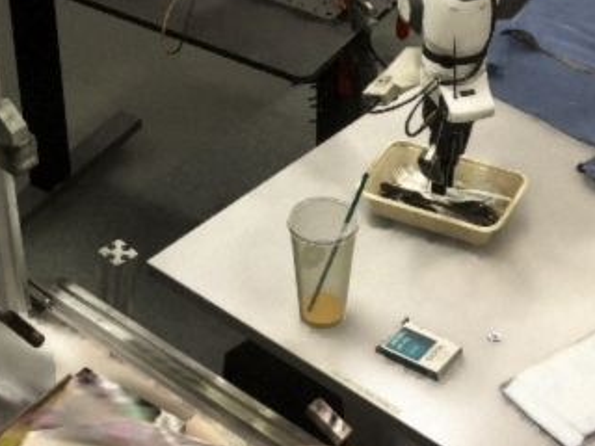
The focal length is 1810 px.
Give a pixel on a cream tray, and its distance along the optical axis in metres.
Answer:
(400, 153), 2.705 metres

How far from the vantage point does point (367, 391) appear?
7.760 feet

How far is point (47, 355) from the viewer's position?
7.937ft

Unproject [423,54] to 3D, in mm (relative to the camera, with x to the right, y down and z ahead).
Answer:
(170, -228, 2466)

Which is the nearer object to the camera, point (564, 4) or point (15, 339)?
point (15, 339)

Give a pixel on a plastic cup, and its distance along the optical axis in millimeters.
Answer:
(328,287), 2396 millimeters

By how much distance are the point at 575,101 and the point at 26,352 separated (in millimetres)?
978

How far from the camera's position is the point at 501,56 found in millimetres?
2934

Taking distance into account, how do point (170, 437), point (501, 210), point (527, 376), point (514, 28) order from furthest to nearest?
point (514, 28) > point (501, 210) > point (527, 376) > point (170, 437)

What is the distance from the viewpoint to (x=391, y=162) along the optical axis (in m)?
2.695

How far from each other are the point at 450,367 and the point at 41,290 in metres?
0.564

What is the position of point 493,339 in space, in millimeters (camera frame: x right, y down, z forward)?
(262, 156, 2436)

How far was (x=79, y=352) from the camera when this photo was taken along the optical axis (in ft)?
7.952

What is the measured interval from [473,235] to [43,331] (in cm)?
61.8

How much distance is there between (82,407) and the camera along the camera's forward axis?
2.214m

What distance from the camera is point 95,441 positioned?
2167 mm

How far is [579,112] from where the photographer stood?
282.9cm

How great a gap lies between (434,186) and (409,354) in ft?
1.036

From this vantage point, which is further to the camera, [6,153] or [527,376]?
[527,376]
